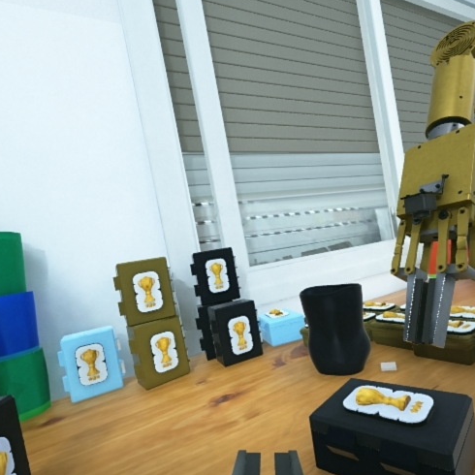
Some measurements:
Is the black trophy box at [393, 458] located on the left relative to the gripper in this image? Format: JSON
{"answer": false}
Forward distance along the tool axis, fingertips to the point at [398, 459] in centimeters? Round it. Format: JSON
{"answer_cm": 7}
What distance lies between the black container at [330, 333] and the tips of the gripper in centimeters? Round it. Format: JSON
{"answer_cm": 34}
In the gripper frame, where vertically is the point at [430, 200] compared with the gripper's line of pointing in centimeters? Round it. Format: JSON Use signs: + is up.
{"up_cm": 18}
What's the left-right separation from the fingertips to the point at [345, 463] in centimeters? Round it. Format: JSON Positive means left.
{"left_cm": -7}
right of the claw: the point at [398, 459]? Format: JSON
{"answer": true}
